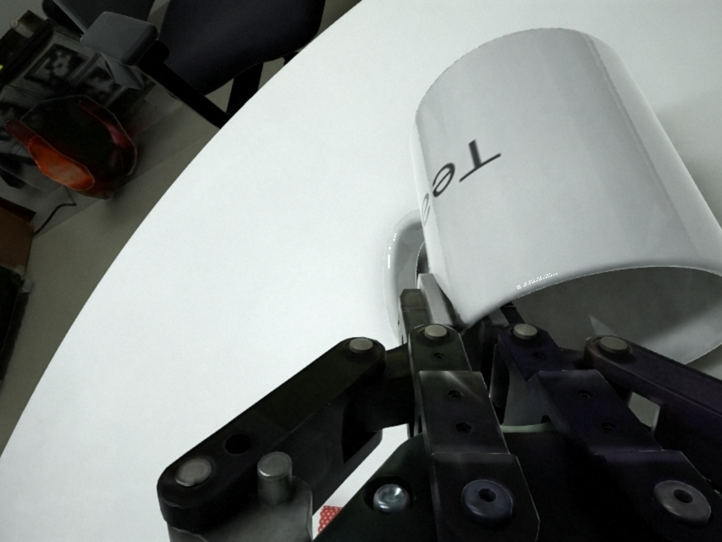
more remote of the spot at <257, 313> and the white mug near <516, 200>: the spot at <257, 313>
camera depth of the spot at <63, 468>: 12.3 inches
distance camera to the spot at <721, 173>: 7.9 inches
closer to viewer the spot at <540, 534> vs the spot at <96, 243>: the spot at <540, 534>
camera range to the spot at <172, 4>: 46.4 inches
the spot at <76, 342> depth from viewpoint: 14.2 inches
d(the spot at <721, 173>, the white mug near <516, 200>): 4.6 inches
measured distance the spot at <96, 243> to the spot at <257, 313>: 73.0 inches
